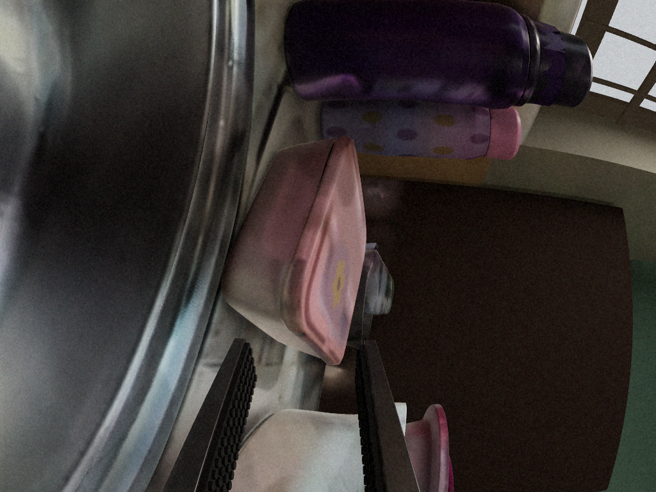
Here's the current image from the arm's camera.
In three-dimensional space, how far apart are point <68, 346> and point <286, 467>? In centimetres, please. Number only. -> 16.0
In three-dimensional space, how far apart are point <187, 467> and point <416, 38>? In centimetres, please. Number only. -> 26.7
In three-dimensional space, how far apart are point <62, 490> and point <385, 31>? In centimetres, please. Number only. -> 31.8
